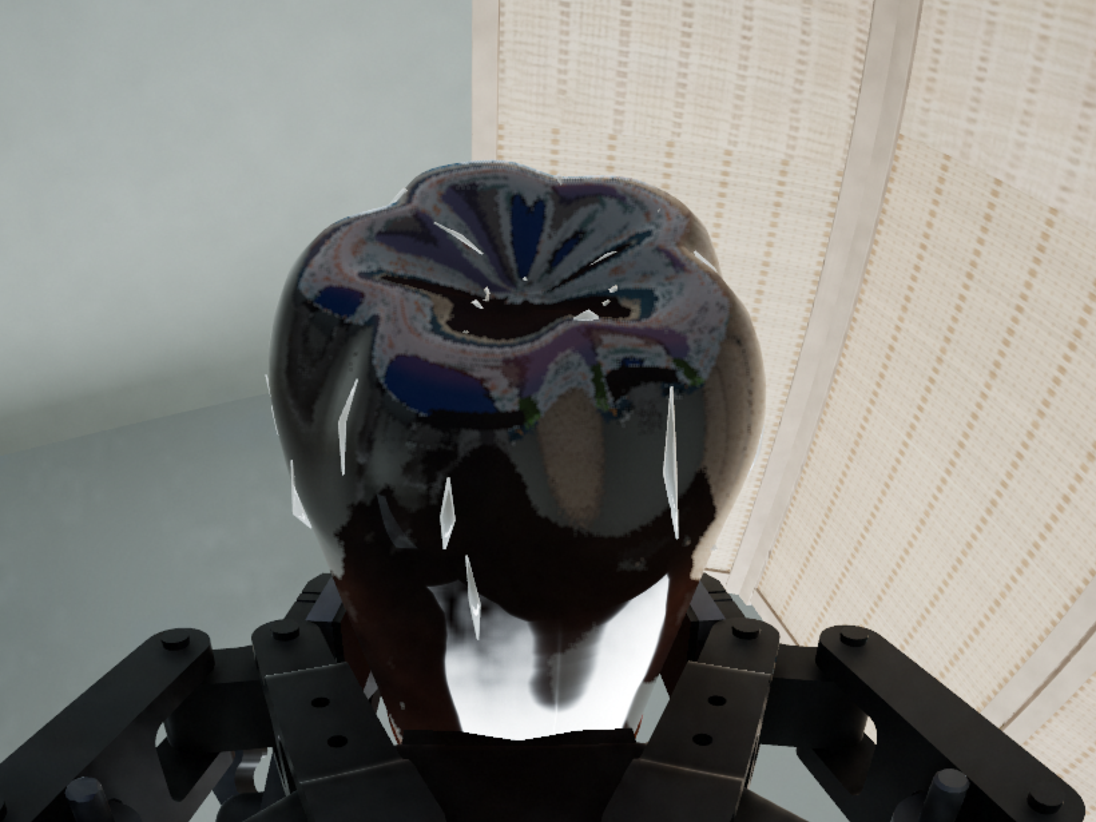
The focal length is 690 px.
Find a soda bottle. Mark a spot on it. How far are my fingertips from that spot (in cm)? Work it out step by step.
Where the fingertips would meet: at (513, 596), depth ≈ 15.2 cm
Soda bottle: at (483, 532), depth ≈ 6.2 cm
Forward = object depth − fingertip depth = 6.2 − 15.2 = -9.0 cm
Right of the fingertips ≈ -0.1 cm
Down from the fingertips ≈ -2.9 cm
Straight-line distance = √(forward² + right² + down²) = √((-9.0)² + (-0.1)² + (-2.9)²) = 9.5 cm
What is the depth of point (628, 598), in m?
0.074
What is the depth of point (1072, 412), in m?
0.477
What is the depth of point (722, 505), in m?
0.073
